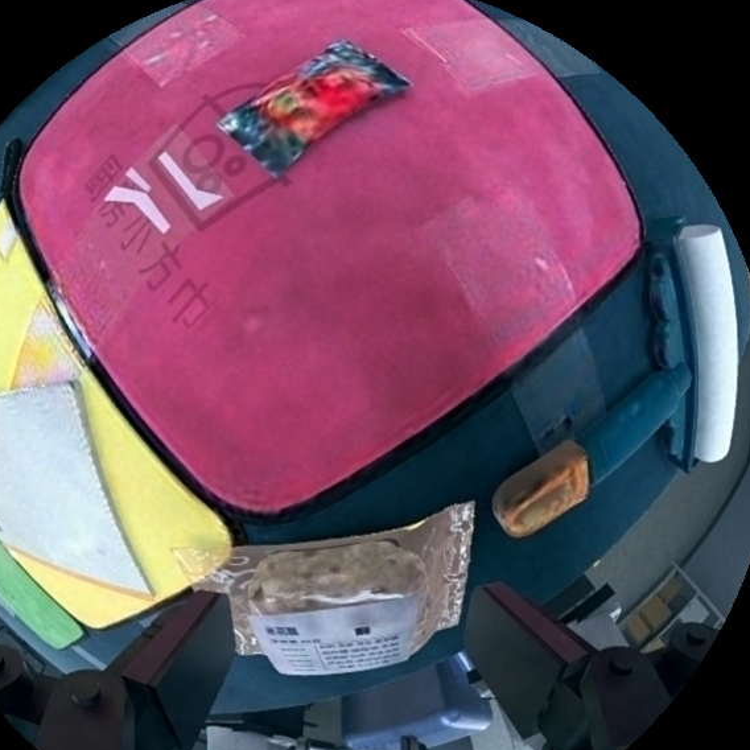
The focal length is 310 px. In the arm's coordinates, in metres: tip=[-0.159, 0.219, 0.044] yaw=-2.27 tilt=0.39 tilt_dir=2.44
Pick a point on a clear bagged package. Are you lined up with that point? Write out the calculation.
Clear bagged package: pixel (357, 602)
Going straight down, the gripper lands at: (344, 484)
Error right in the picture ≈ 0.005 m
Error up in the picture ≈ -0.039 m
Picture right, in the arm's axes = (cos(yaw), sin(yaw)) = (cos(-2.27), sin(-2.27)) = (-0.644, -0.765)
Picture up, in the arm's axes = (-sin(yaw), cos(yaw)) = (0.765, -0.644)
Move = error right × picture right + error up × picture up = 0.005 × (-0.644, -0.765) + (-0.039) × (0.765, -0.644) = (-0.033, 0.021) m
Target = tip + move = (-0.159, 0.219) + (-0.033, 0.021) = (-0.192, 0.240) m
Length of the move = √((-0.033)² + 0.021²) = 0.039 m
Lined up (within 0.02 m)? 0.039 ≥ 0.02, so no
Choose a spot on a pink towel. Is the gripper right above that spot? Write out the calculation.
Pink towel: pixel (185, 248)
Going straight down, the gripper lands at: (344, 484)
Error right in the picture ≈ -0.062 m
Error up in the picture ≈ 0.100 m
Picture right, in the arm's axes = (cos(yaw), sin(yaw)) = (cos(-2.27), sin(-2.27)) = (-0.644, -0.765)
Picture up, in the arm's axes = (-sin(yaw), cos(yaw)) = (0.765, -0.644)
Move = error right × picture right + error up × picture up = -0.062 × (-0.644, -0.765) + 0.100 × (0.765, -0.644) = (0.116, -0.017) m
Target = tip + move = (-0.159, 0.219) + (0.116, -0.017) = (-0.043, 0.202) m
Length of the move = √(0.116² + (-0.017)²) = 0.117 m
Lined up (within 0.02 m)? 0.117 ≥ 0.02, so no
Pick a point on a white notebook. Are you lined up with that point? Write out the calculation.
White notebook: pixel (54, 503)
Going straight down, the gripper lands at: (344, 484)
Error right in the picture ≈ -0.181 m
Error up in the picture ≈ -0.024 m
Picture right, in the arm's axes = (cos(yaw), sin(yaw)) = (cos(-2.27), sin(-2.27)) = (-0.644, -0.765)
Picture up, in the arm's axes = (-sin(yaw), cos(yaw)) = (0.765, -0.644)
Move = error right × picture right + error up × picture up = -0.181 × (-0.644, -0.765) + (-0.024) × (0.765, -0.644) = (0.098, 0.154) m
Target = tip + move = (-0.159, 0.219) + (0.098, 0.154) = (-0.061, 0.373) m
Length of the move = √(0.098² + 0.154²) = 0.183 m
Lined up (within 0.02 m)? 0.183 ≥ 0.02, so no
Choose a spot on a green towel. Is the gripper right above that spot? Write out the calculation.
Green towel: pixel (62, 626)
Going straight down, the gripper lands at: (344, 484)
Error right in the picture ≈ -0.345 m
Error up in the picture ≈ -0.247 m
Picture right, in the arm's axes = (cos(yaw), sin(yaw)) = (cos(-2.27), sin(-2.27)) = (-0.644, -0.765)
Picture up, in the arm's axes = (-sin(yaw), cos(yaw)) = (0.765, -0.644)
Move = error right × picture right + error up × picture up = -0.345 × (-0.644, -0.765) + (-0.247) × (0.765, -0.644) = (0.033, 0.423) m
Target = tip + move = (-0.159, 0.219) + (0.033, 0.423) = (-0.126, 0.642) m
Length of the move = √(0.033² + 0.423²) = 0.424 m
Lined up (within 0.02 m)? 0.424 ≥ 0.02, so no
